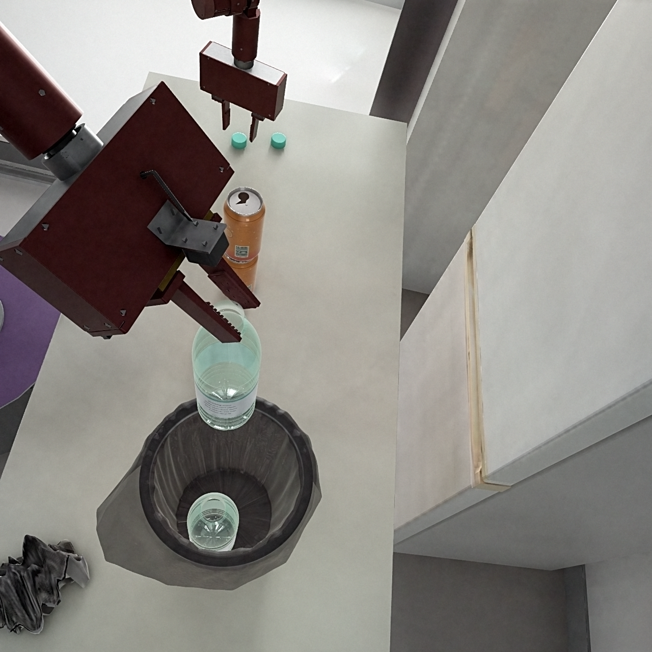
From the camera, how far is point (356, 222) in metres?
1.198

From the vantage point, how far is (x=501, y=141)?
1.470 metres

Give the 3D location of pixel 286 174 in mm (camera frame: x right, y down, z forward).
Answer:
(-84, -322, 1230)

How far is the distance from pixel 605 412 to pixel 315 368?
0.506 m

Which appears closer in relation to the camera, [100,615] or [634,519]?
[100,615]

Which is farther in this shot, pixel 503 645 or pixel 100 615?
pixel 503 645

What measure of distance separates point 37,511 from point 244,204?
0.540 m

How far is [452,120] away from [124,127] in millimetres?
1212

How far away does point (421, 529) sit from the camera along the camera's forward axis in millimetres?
1306

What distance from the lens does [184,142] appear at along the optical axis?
41.5cm

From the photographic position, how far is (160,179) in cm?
38.4

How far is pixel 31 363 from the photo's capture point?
4.626 feet

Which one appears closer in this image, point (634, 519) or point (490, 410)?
point (490, 410)

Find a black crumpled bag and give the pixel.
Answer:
(18,587)

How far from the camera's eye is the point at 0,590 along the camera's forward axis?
0.735 m

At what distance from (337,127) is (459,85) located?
0.998 ft

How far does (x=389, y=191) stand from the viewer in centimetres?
125.7

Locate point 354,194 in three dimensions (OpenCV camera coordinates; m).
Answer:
(0.062, -0.281, 1.236)
